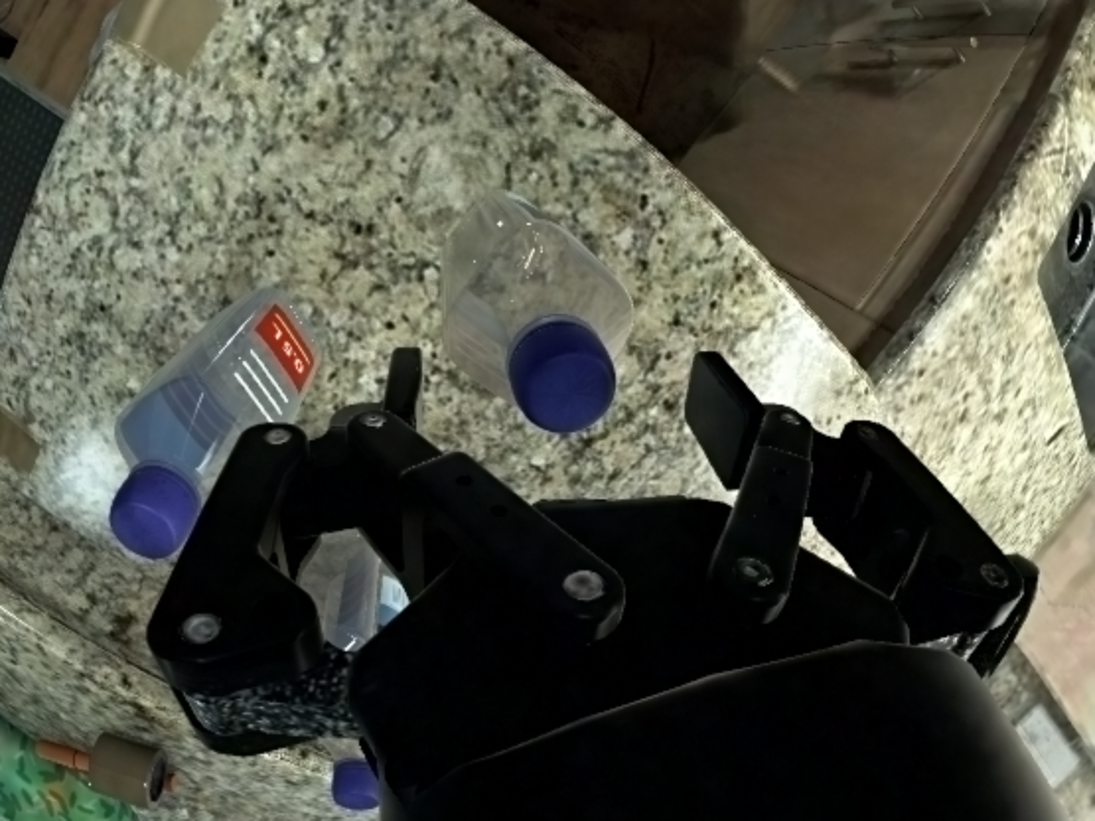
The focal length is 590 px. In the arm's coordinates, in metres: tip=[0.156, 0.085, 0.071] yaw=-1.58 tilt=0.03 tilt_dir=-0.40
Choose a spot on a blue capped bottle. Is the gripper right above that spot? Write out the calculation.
Blue capped bottle: at (525, 267)
Where the gripper would land: (498, 244)
Error right in the picture ≈ -0.005 m (measured in the arm's xy plane; from this camera angle, the point appears right of the landing spot)
Error up in the picture ≈ 0.022 m (measured in the arm's xy plane; from this camera angle, the point appears below the landing spot)
Picture right, in the arm's axes = (cos(yaw), sin(yaw)) = (cos(-1.58), sin(-1.58)) = (-0.009, -1.000)
Picture up, in the arm's axes = (-sin(yaw), cos(yaw)) = (1.000, -0.009)
Move = error right × picture right + error up × picture up = -0.005 × (-0.009, -1.000) + 0.022 × (1.000, -0.009) = (0.022, 0.005) m
Goal = tip + move = (0.156, 0.085) + (0.022, 0.005) = (0.178, 0.090) m
Length of the move = √(0.022² + 0.005²) = 0.023 m
Lined up (within 0.02 m)? 0.023 ≥ 0.02, so no
